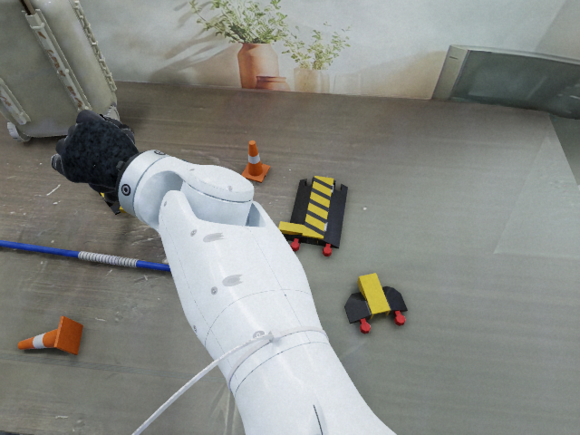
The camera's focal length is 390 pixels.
Between the blue cable seen at x=118, y=260 and the cone seen at x=65, y=343, which is at greater depth? Answer: the blue cable
Between the spot at pixel x=262, y=361 and the spot at pixel x=470, y=381, which is at greater depth? Answer: the spot at pixel x=470, y=381
Between the spot at pixel x=48, y=145 and the cable protector end cap seen at x=371, y=290, which is at greater depth? Answer: the spot at pixel x=48, y=145
Between the spot at pixel x=307, y=269 and the spot at pixel x=298, y=127, which is at greater depth? Answer: the spot at pixel x=298, y=127
